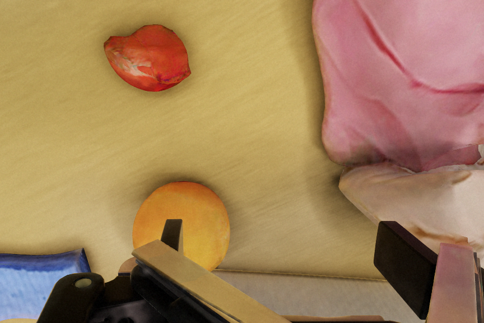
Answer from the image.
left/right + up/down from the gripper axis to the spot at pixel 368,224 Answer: right by 11.5 cm, down by 6.7 cm
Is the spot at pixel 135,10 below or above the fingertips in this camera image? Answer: above
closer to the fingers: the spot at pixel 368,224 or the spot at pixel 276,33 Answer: the spot at pixel 276,33
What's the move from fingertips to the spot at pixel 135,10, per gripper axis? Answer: left by 8.1 cm, up by 11.0 cm, forward by 11.4 cm
